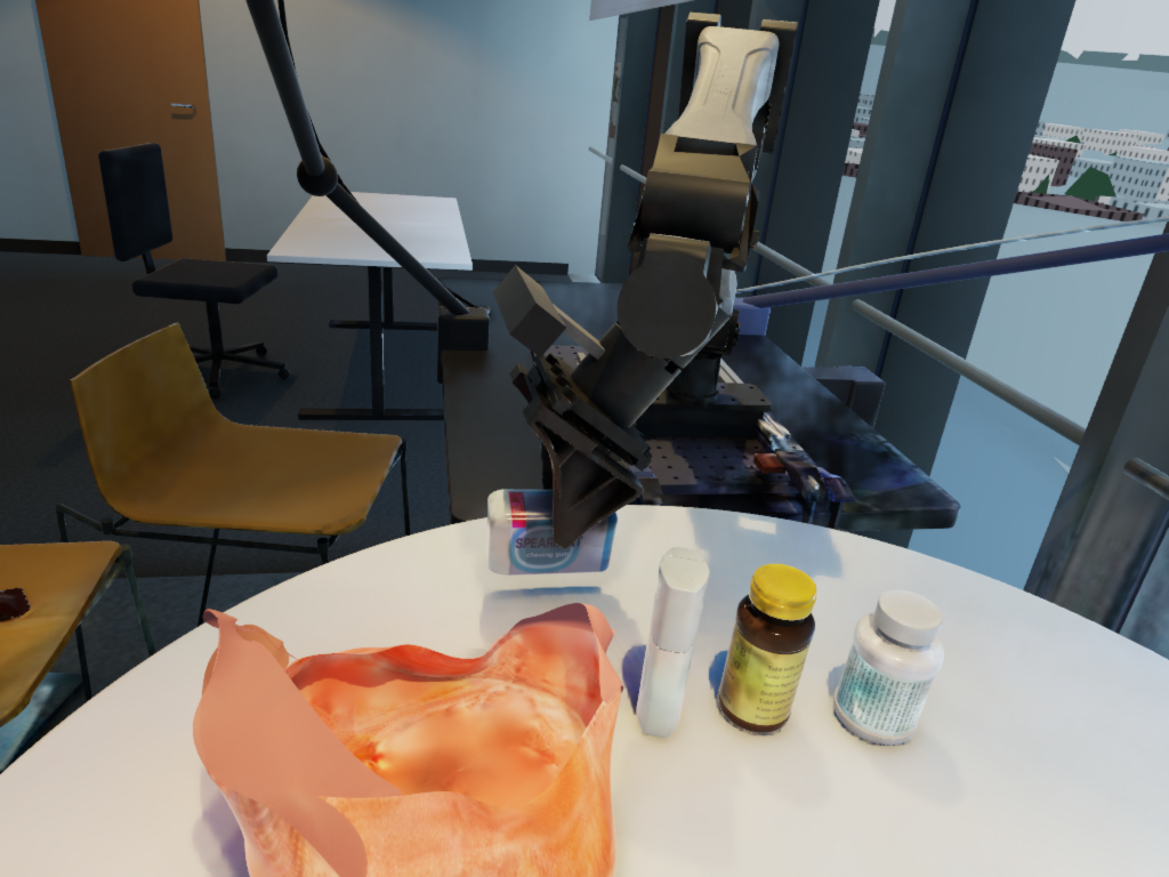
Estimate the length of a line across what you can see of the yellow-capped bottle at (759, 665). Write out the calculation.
True size ≈ 4.7 cm
Endpoints: (727, 656), (800, 677)
Size in pixels = √((800 - 727)² + (677 - 656)²) = 76 px
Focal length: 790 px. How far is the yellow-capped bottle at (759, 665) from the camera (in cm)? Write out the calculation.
Distance = focal length × true size / size in pixels = 790 × 4.7 / 76 = 48.9 cm
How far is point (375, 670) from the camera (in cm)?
51.2
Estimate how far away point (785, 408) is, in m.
1.148
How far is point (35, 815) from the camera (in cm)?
42.2
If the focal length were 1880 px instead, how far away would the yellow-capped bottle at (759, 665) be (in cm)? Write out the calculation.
Distance = focal length × true size / size in pixels = 1880 × 4.7 / 76 = 116.3 cm
